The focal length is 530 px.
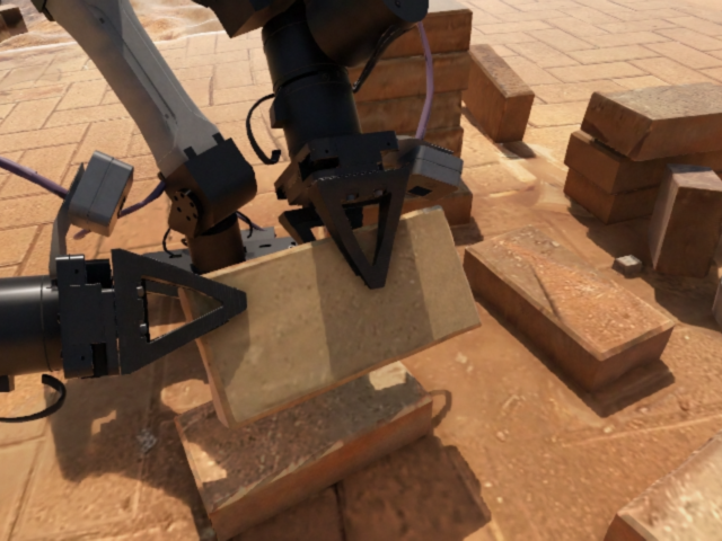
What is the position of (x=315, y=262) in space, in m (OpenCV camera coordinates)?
(-0.031, -0.006, 0.351)

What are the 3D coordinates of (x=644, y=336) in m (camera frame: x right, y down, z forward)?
(0.260, 0.061, 0.497)

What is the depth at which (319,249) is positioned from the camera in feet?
1.16

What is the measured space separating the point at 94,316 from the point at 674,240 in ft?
1.88

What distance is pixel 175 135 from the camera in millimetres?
506

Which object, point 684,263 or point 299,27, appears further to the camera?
point 684,263

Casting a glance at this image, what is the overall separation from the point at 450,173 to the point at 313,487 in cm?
27.1

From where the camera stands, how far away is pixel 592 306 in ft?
1.73

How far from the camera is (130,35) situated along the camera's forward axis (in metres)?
0.49

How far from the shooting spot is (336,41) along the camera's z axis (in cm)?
34.3

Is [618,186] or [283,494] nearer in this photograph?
[283,494]

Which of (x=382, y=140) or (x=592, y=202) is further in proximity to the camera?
(x=592, y=202)

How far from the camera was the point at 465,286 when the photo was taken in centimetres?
39.5

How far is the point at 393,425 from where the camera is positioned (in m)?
0.44

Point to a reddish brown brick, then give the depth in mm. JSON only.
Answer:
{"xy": [608, 334], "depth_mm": 498}

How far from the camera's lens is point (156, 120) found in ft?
1.66

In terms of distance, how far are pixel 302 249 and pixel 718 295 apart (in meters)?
0.47

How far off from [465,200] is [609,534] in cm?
43.4
